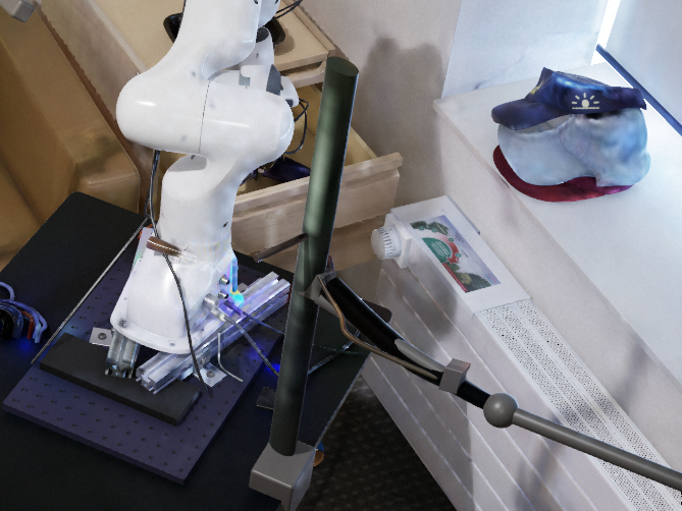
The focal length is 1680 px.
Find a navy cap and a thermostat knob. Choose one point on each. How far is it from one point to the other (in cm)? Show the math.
Navy cap: at (542, 104), depth ~ 299.6 cm
Thermostat knob: at (383, 247), depth ~ 313.4 cm
Difference in the image plane ~ 37.7 cm
Depth difference = 313.4 - 299.6 = 13.8 cm
Total distance = sqrt(difference in the image plane**2 + depth difference**2) = sqrt(37.7**2 + 13.8**2) = 40.1 cm
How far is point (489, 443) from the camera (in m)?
3.027
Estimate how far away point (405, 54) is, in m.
3.258
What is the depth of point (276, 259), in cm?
323.1
